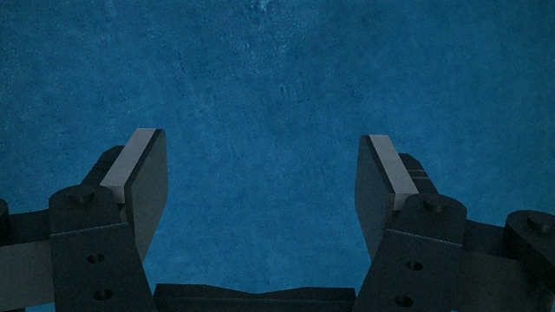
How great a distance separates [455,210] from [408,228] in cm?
1.3

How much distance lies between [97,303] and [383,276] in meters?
0.04

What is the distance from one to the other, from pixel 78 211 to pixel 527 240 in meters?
0.08

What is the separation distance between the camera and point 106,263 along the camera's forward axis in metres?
0.08

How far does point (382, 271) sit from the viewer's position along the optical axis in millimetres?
82

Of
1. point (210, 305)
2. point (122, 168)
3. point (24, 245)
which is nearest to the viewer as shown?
point (210, 305)

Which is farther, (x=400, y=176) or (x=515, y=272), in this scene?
(x=400, y=176)

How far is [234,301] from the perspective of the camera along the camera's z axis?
85 millimetres

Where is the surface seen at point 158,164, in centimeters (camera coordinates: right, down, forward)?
(-3.0, 0.2, 14.5)

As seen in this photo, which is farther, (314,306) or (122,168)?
(122,168)

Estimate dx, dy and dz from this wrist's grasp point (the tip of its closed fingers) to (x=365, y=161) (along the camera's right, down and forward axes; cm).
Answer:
(2.6, -0.2, -0.9)

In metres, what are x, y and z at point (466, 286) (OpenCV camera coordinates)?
(0.036, 0.025, 0.110)

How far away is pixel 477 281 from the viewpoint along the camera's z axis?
0.11 m

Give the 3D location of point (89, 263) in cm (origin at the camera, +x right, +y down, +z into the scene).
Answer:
(-2.7, 1.5, 8.2)

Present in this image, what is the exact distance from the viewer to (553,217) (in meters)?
0.11

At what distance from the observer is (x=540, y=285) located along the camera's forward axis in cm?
10.5

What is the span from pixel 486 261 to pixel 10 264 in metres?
0.09

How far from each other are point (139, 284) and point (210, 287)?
0.01 metres

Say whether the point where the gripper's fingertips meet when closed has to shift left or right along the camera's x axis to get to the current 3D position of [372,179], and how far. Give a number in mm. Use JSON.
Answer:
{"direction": "right", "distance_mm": 27}

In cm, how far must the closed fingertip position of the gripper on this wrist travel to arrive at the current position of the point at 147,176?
3.3

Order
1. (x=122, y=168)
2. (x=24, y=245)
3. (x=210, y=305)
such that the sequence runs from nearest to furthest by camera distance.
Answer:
(x=210, y=305), (x=24, y=245), (x=122, y=168)

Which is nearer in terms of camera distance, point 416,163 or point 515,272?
point 515,272

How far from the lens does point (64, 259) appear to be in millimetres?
82

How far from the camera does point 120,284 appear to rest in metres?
0.08

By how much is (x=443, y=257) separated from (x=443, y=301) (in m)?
0.01

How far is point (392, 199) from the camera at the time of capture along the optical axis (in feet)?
0.39
